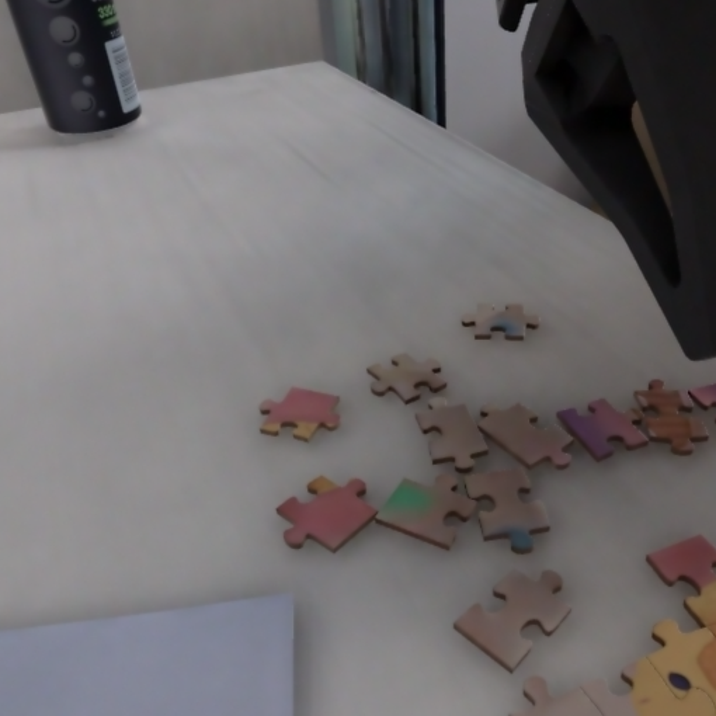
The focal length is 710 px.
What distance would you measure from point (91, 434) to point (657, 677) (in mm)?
161

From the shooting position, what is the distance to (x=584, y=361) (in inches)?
8.68

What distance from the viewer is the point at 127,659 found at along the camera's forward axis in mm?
145

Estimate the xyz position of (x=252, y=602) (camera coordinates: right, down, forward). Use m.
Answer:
(-0.022, 0.052, 0.152)

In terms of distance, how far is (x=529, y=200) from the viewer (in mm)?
324

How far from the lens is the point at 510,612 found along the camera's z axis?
0.482 feet

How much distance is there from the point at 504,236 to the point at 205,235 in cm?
13.0

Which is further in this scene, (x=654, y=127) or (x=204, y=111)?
(x=204, y=111)

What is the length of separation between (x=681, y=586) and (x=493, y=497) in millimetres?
46

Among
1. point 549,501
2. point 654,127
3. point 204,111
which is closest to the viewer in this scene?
point 654,127

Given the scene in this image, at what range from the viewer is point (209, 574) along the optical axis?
0.544 ft

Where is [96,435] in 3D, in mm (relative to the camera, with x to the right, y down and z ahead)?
(-76, 23, 211)

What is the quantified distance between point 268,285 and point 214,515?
11.8 centimetres

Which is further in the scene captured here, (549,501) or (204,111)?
(204,111)

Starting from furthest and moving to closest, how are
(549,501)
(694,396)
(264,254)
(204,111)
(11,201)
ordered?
1. (204,111)
2. (11,201)
3. (264,254)
4. (694,396)
5. (549,501)

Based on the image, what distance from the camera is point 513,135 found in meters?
1.656

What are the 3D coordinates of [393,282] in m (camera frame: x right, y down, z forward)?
(0.014, -0.028, 0.271)

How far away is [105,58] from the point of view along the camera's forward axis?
42.7cm

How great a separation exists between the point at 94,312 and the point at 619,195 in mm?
196

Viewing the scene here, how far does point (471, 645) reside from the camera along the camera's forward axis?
145 mm

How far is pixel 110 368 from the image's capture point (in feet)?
0.787

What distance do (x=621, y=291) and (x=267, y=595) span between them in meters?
0.167
